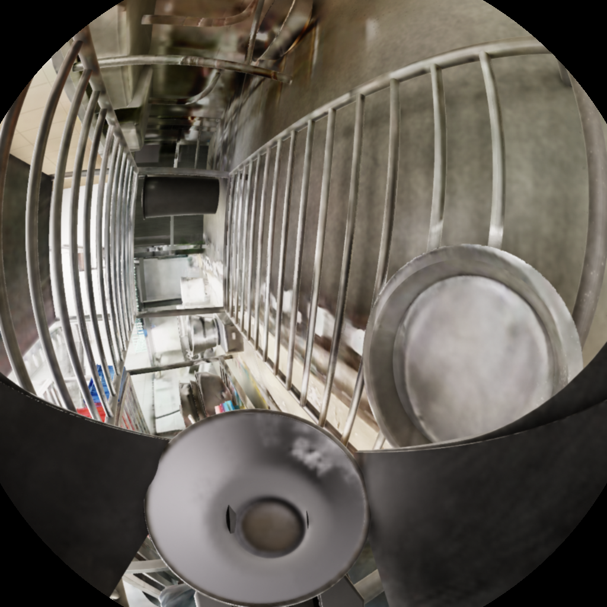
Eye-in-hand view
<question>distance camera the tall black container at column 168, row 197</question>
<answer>1.455 m</answer>
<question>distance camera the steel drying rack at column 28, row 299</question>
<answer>0.491 m</answer>
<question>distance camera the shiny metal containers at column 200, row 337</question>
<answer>1.287 m</answer>
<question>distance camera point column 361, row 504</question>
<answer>0.049 m</answer>
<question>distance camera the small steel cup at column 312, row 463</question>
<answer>0.071 m</answer>
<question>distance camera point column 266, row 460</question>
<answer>0.079 m</answer>
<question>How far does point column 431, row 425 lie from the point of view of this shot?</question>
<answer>0.252 m</answer>
